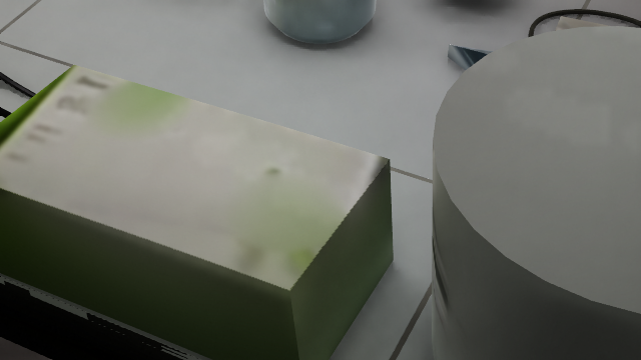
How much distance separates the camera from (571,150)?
18.62 inches

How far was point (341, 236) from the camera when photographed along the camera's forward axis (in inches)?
21.11

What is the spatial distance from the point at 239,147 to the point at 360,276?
0.100m

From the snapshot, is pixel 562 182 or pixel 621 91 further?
pixel 621 91

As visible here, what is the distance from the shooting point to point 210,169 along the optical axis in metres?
0.564

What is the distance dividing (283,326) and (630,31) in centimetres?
23.9

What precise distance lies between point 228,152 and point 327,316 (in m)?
0.107

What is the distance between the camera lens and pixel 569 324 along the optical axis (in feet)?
1.394

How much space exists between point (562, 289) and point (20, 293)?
350 millimetres

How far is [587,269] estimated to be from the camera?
16.51 inches

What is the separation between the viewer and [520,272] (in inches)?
16.69

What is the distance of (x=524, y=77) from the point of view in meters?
0.513

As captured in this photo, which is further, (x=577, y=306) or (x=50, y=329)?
(x=50, y=329)

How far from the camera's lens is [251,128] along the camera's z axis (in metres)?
0.592

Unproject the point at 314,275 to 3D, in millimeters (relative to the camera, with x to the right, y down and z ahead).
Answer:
(-3, 48, 519)

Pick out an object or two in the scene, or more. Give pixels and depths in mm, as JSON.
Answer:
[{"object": "cord", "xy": [554, 14], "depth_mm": 813}, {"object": "box", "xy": [201, 232], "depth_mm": 526}]

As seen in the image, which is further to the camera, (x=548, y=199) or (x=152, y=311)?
(x=152, y=311)

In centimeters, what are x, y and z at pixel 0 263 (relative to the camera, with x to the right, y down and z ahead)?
(-19.1, 5.0, 61.1)
